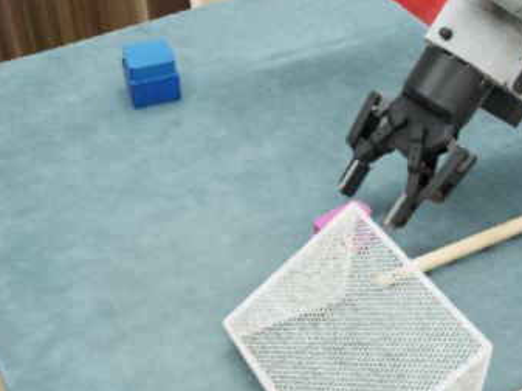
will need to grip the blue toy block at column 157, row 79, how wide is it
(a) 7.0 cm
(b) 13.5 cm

a

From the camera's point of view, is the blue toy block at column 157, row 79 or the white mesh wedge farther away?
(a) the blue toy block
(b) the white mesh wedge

a

